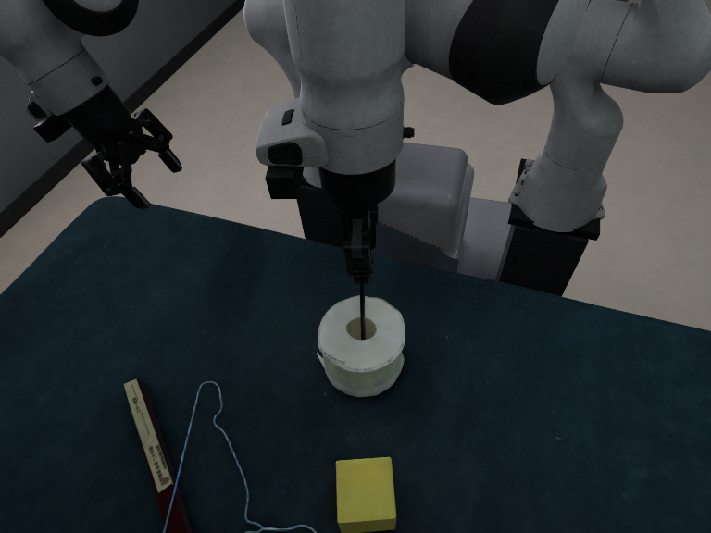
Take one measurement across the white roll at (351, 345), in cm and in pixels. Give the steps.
True size ≈ 12.3 cm
Edges: (317, 344), (402, 348)
Size in pixels = sqrt((402 - 317)^2 + (348 - 344)^2) = 85 px
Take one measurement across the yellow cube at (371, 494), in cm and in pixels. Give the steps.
True size ≈ 7.0 cm
Edges: (337, 497), (394, 493)
Size in pixels = sqrt((394 - 337)^2 + (497 - 493)^2) = 57 px
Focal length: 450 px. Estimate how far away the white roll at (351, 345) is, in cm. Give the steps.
Depth = focal length * true size / size in pixels = 450 * 12.3 / 85 = 65.1 cm
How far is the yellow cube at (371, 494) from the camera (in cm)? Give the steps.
Depth = focal length * true size / size in pixels = 450 * 7.0 / 57 = 55.3 cm
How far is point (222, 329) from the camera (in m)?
0.80
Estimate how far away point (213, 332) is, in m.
0.80
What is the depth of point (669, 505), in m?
0.58
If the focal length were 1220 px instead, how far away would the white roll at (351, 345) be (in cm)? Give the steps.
Depth = focal length * true size / size in pixels = 1220 * 12.3 / 85 = 176.5 cm
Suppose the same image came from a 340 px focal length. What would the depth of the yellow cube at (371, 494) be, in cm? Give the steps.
Depth = focal length * true size / size in pixels = 340 * 7.0 / 57 = 41.8 cm
